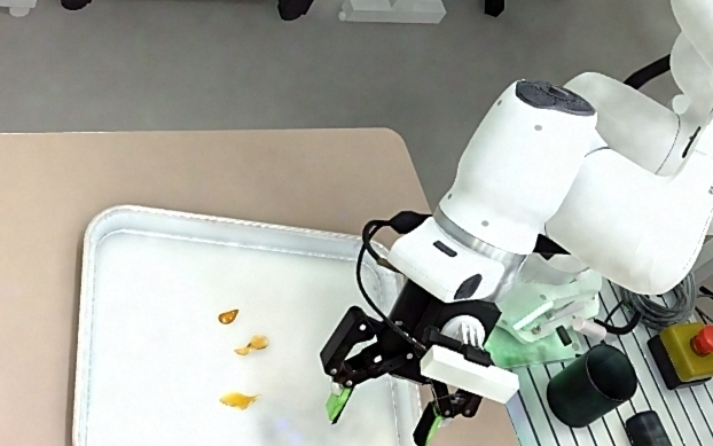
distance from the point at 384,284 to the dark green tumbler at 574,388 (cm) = 33
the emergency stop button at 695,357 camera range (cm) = 144
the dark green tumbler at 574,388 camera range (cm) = 132
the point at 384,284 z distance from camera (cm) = 117
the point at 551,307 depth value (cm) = 137
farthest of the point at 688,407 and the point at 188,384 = point at 688,407
